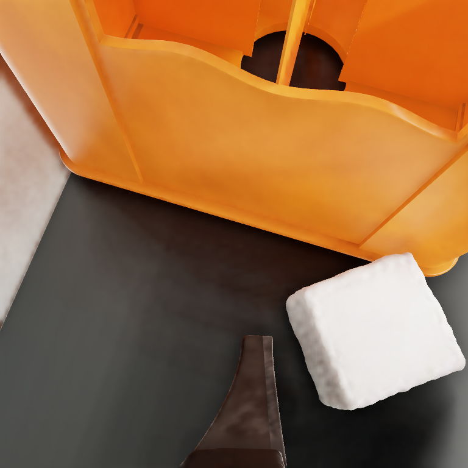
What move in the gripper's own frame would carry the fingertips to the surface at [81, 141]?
Left 8.0 centimetres, then up 5.7 centimetres, then forward 2.5 centimetres.

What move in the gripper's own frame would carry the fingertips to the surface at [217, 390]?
Left 4.3 centimetres, then down 1.3 centimetres, then forward 0.8 centimetres.

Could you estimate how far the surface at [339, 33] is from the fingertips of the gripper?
12.4 centimetres.

